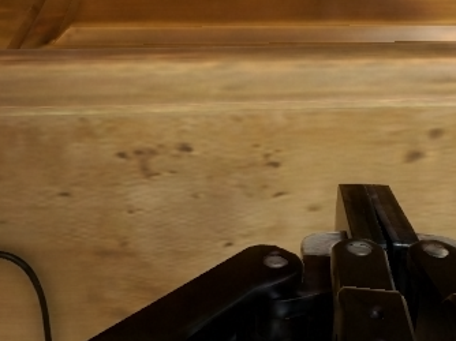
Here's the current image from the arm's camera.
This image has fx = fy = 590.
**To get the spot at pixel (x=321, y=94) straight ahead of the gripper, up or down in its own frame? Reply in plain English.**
Go up.

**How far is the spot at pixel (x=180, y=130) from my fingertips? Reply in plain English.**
7.4 cm.

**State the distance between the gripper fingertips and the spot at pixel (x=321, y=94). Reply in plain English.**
roughly 5.5 cm

